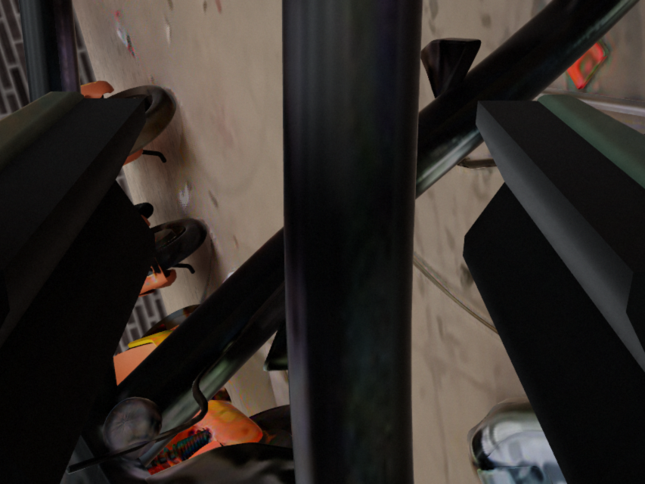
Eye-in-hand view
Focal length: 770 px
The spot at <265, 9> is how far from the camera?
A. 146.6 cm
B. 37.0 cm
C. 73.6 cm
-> A
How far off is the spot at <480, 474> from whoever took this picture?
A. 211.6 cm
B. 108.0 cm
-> B
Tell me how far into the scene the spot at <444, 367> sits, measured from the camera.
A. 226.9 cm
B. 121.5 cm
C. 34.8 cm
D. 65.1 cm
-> B
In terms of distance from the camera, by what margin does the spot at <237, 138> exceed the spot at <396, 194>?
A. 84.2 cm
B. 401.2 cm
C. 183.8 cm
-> C
